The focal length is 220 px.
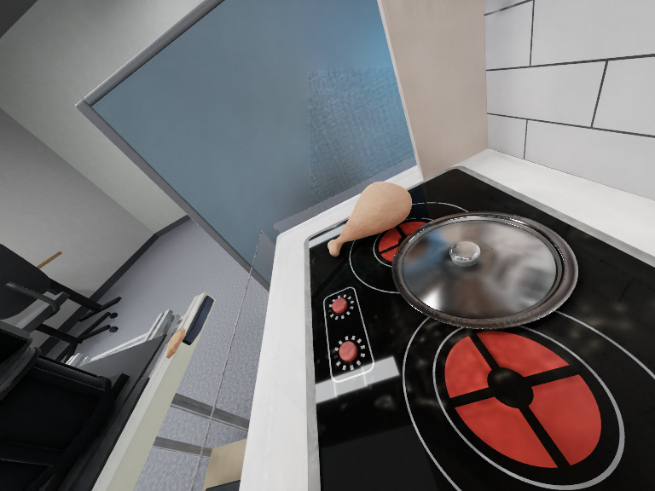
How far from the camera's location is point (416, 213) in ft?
0.681

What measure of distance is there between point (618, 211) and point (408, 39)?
0.192 m

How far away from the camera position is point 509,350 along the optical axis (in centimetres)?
10.4

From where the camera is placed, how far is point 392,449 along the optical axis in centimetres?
9.8

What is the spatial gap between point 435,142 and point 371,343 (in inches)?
8.34

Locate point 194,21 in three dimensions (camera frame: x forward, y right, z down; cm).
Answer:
(24.3, -14.9, -25.2)

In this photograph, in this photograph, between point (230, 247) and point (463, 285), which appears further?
point (230, 247)

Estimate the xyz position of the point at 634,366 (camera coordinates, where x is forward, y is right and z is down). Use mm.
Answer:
(84, 119, 47)

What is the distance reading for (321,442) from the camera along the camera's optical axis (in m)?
0.112

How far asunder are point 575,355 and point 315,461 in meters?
0.129

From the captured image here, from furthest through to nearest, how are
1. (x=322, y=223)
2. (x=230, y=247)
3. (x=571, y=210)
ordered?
1. (x=230, y=247)
2. (x=322, y=223)
3. (x=571, y=210)

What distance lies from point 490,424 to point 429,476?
0.033 meters

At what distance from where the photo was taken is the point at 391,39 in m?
0.178

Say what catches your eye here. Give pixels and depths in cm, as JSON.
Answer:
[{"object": "toy chicken drumstick", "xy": [381, 204], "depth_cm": 18.2}, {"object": "silver pot lid", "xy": [501, 287], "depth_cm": 12.2}]

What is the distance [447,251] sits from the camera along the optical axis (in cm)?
15.4

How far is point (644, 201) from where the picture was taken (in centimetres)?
12.8

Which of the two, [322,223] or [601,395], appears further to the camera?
[322,223]

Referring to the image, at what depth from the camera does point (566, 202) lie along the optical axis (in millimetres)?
150
